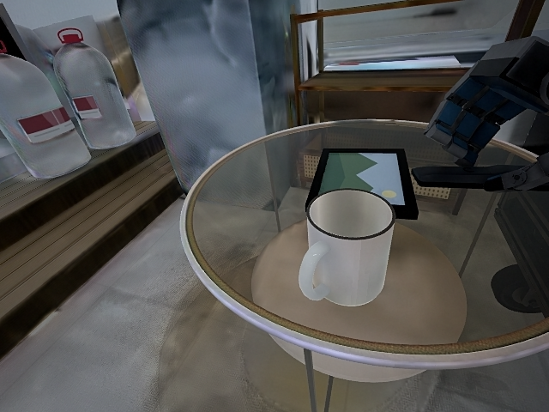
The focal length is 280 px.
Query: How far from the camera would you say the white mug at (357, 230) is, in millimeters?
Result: 310 millimeters.
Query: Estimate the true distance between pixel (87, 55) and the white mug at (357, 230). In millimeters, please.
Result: 1580 millimeters.
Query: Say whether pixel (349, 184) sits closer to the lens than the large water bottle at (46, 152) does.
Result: Yes.
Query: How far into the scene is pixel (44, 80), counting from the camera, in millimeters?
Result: 1158 millimeters.
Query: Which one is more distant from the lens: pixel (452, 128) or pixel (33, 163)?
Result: Pixel (33, 163).
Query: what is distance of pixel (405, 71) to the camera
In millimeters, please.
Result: 1096 millimeters.
